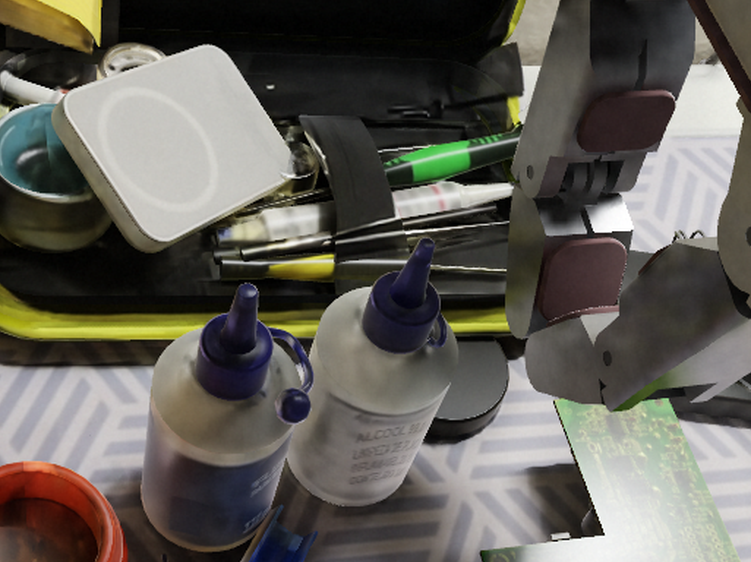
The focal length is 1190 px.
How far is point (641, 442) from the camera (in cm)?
47.2
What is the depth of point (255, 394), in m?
0.390
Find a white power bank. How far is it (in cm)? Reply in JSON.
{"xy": [198, 152], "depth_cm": 51.0}
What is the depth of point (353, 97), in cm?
58.8
